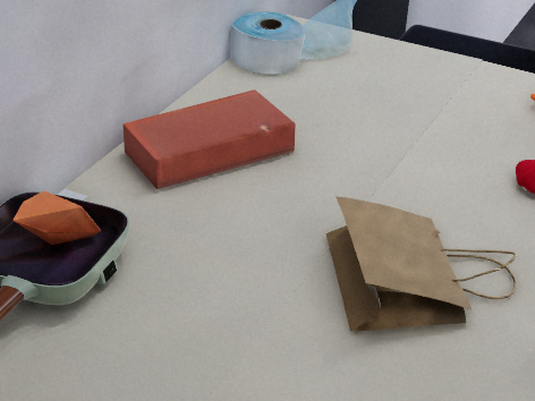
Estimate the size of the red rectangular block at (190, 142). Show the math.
True span ≈ 24.4 cm
Endpoints: (130, 159), (286, 116)
Span in the image = sqrt((286 - 130)^2 + (159 - 116)^2) = 162 px
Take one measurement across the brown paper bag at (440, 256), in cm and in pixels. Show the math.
True span ≈ 24.6 cm
Endpoints: (333, 264), (515, 252)
Span in the image = sqrt((515 - 333)^2 + (264 - 252)^2) = 182 px
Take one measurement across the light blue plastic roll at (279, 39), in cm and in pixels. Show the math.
True span ≈ 23.5 cm
Endpoints: (230, 50), (352, 25)
Span in the image = sqrt((352 - 230)^2 + (50 - 25)^2) = 125 px
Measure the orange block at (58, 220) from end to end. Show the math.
True span ≈ 8.9 cm
Endpoints: (26, 200), (85, 237)
Span in the image = sqrt((85 - 26)^2 + (237 - 200)^2) = 70 px
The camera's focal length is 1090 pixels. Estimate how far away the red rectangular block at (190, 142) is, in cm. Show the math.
Distance from the camera = focal length * true span / span in the image = 1090 * 24.4 / 162 = 164.2 cm
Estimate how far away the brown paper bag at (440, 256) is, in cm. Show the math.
Distance from the camera = focal length * true span / span in the image = 1090 * 24.6 / 182 = 147.3 cm
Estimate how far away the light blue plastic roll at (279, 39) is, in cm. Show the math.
Distance from the camera = focal length * true span / span in the image = 1090 * 23.5 / 125 = 204.9 cm
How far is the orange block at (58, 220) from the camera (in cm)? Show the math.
Distance from the camera = focal length * true span / span in the image = 1090 * 8.9 / 70 = 138.6 cm
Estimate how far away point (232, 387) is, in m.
1.252
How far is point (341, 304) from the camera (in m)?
1.388
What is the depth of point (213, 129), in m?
1.632
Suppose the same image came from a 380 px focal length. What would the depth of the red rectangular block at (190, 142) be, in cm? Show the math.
Distance from the camera = focal length * true span / span in the image = 380 * 24.4 / 162 = 57.2 cm
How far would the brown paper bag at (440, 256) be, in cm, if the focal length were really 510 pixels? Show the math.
Distance from the camera = focal length * true span / span in the image = 510 * 24.6 / 182 = 68.9 cm
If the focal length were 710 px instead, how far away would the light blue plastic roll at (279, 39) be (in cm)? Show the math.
Distance from the camera = focal length * true span / span in the image = 710 * 23.5 / 125 = 133.5 cm
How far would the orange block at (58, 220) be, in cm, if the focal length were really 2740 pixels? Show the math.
Distance from the camera = focal length * true span / span in the image = 2740 * 8.9 / 70 = 348.4 cm
